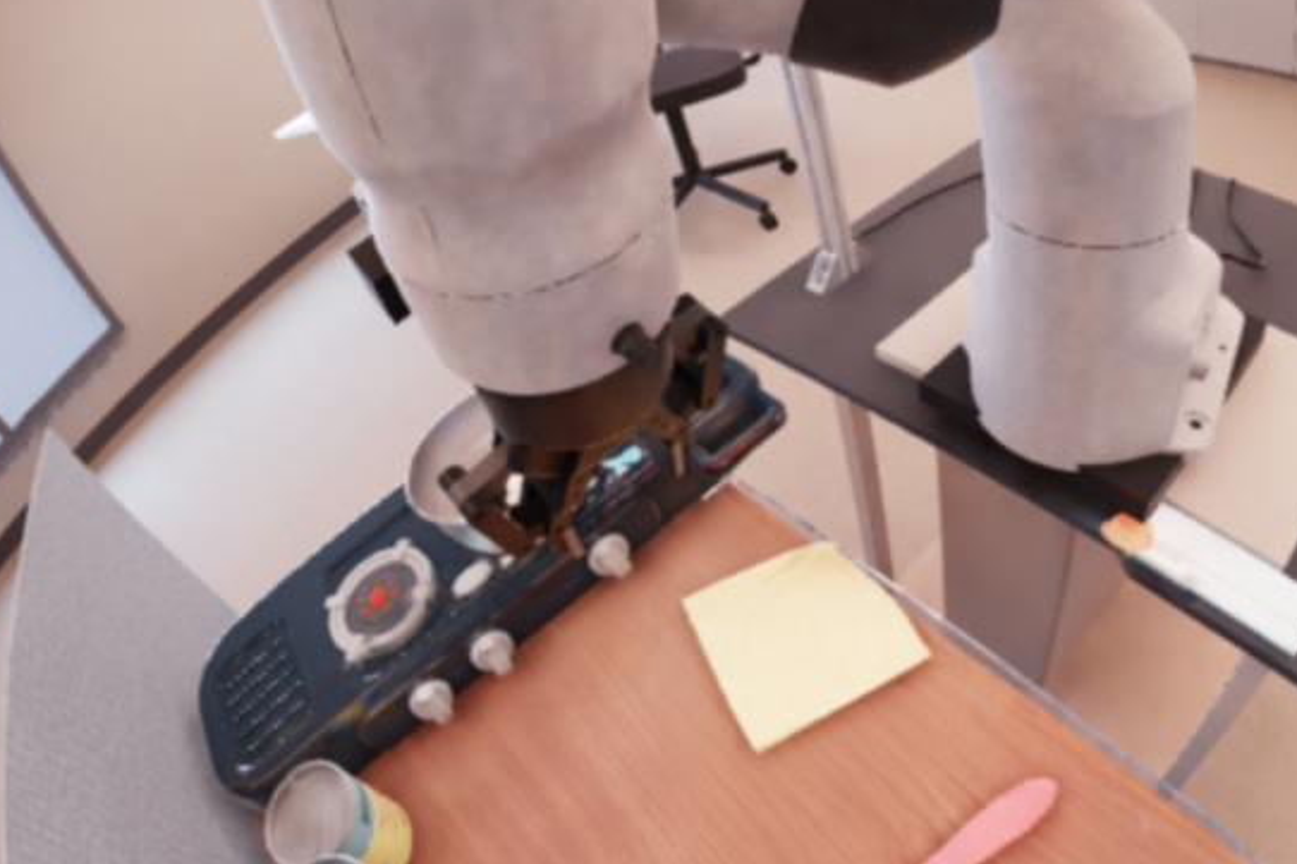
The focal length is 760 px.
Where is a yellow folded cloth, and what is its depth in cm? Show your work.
Position in the image: (771, 640)
Endpoints: (715, 679), (881, 586)
Apparent size = sqrt((881 - 715)^2 + (679 - 586)^2) = 190 px
Real size ≈ 10.3 cm
Depth = focal length * real size / apparent size = 760 * 10.3 / 190 = 41.2 cm
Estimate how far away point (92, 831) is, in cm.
25.9
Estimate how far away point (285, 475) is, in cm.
200.9
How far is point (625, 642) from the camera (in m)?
0.43
